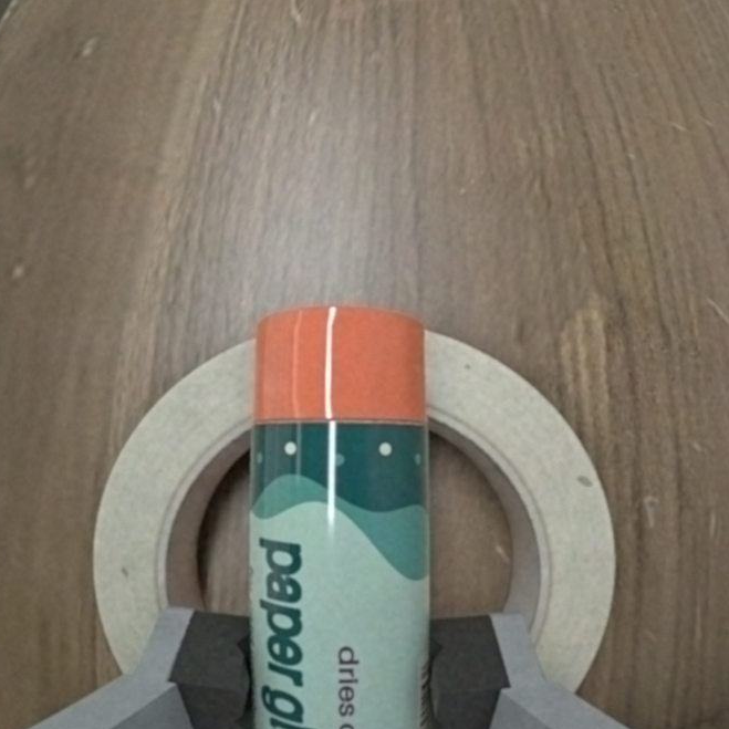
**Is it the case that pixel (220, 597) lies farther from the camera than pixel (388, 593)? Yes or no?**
yes

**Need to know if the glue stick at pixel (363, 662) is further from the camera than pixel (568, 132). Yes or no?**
no

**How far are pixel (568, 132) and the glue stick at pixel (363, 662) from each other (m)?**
approximately 0.156 m

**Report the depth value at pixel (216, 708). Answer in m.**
approximately 0.063 m

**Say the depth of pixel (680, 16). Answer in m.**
approximately 0.163 m

